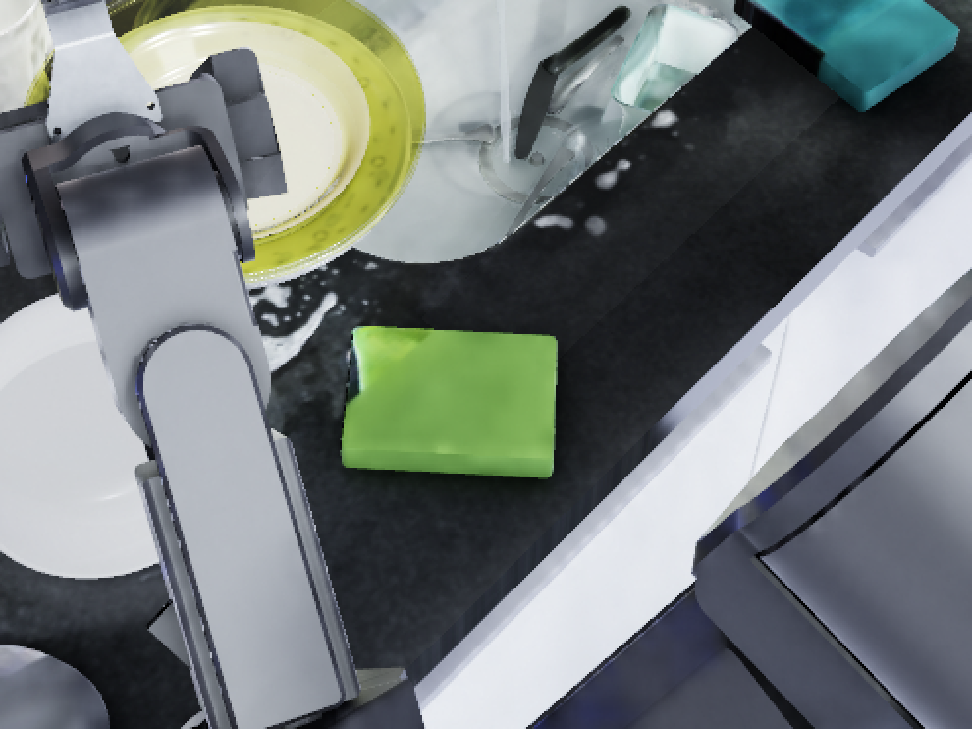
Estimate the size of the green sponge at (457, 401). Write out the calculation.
Actual span: about 11.1 cm
Endpoints: (345, 396), (555, 407)
Span in pixels = sqrt((555 - 345)^2 + (407 - 396)^2) = 210 px
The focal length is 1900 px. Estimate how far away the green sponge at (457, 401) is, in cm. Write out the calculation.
Depth = focal length * actual span / span in pixels = 1900 * 11.1 / 210 = 100.4 cm
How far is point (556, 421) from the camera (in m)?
1.022
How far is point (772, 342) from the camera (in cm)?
120.6
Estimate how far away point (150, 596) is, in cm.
96.1
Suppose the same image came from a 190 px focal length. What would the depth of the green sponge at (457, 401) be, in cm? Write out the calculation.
Depth = focal length * actual span / span in pixels = 190 * 11.1 / 210 = 10.0 cm
